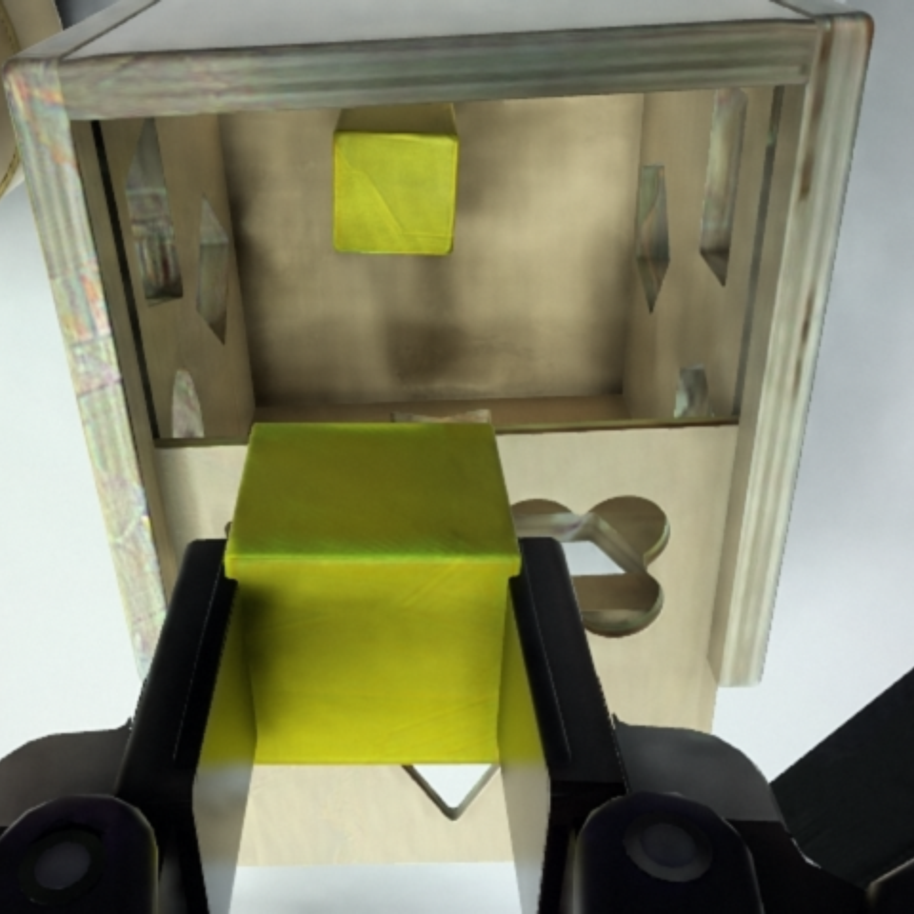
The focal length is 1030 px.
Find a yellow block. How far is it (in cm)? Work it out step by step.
Position in the image: (410, 168)
Edge pixels: (333, 178), (456, 178)
Size in pixels = 456 - 333 = 123 px
True size ≈ 2.9 cm
Depth = focal length · true size / size in pixels = 1030 · 2.9 / 123 = 24.3 cm
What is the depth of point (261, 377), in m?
0.33
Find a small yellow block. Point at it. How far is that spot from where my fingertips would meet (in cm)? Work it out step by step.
Where the fingertips would meet: pixel (373, 598), depth ≈ 11.6 cm
Small yellow block: pixel (412, 509), depth ≈ 10.8 cm
Forward = object depth - fingertip depth = 10.8 - 11.6 = -0.8 cm
Right of the fingertips ≈ 0.4 cm
Down from the fingertips ≈ -1.0 cm
Distance = √(forward² + right² + down²) = √((-0.8)² + 0.4² + (-1.0)²) = 1.3 cm
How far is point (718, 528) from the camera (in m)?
0.22
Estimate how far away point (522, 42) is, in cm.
16.2
